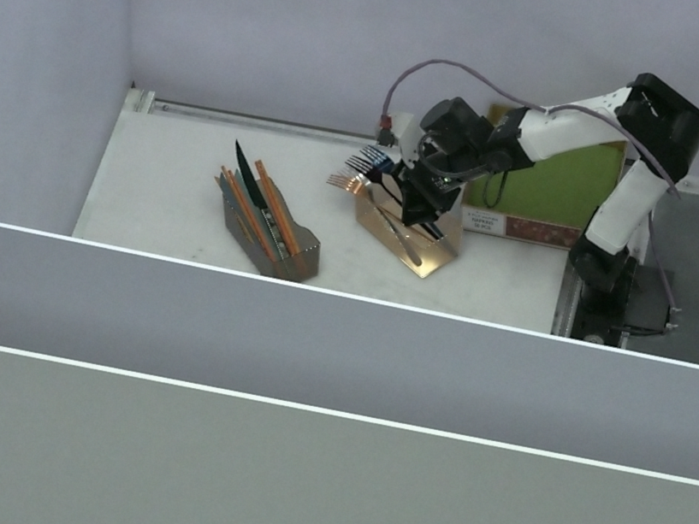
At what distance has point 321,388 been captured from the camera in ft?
10.445

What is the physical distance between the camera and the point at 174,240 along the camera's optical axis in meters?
4.393

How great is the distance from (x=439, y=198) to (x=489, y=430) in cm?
113.8

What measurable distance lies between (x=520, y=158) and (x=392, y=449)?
1.213 metres

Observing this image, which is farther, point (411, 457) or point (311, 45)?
point (311, 45)

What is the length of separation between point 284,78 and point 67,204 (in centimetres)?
43.2

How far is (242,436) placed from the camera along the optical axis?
3031 mm

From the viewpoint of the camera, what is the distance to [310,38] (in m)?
4.508

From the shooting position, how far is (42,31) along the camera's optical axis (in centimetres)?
400.8

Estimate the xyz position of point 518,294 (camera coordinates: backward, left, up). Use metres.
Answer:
(-4.344, -0.245, -0.047)

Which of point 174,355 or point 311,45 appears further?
point 311,45

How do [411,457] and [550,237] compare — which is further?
[550,237]

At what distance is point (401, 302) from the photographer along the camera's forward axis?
4.326 m

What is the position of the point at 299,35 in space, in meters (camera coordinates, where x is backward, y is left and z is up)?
(-4.508, 0.075, 0.341)

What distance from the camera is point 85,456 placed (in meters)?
3.111

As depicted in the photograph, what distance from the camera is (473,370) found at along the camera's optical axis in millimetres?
3105

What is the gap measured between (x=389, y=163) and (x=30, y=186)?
583mm
